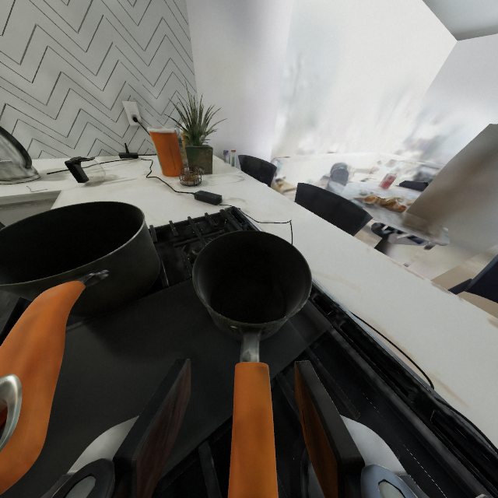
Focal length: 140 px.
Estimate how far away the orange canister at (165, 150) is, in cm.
71.8
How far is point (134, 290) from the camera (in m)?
0.255
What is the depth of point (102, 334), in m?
0.240
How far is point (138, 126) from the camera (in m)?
1.081
